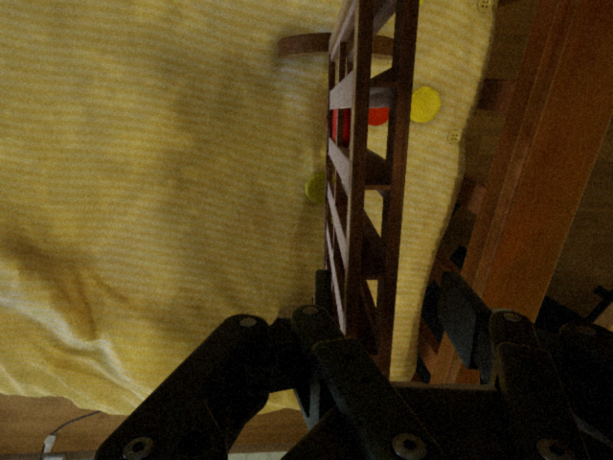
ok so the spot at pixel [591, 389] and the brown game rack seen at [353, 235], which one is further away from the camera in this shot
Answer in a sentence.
That's the brown game rack seen at [353, 235].
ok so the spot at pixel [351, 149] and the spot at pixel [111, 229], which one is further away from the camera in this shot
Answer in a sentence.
That's the spot at pixel [111, 229].
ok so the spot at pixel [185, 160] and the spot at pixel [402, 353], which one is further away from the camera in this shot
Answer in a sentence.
That's the spot at pixel [402, 353].
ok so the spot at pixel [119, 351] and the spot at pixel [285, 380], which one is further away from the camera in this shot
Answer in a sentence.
That's the spot at pixel [119, 351].
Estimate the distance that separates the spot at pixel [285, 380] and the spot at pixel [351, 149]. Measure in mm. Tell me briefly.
Approximately 82 millimetres.
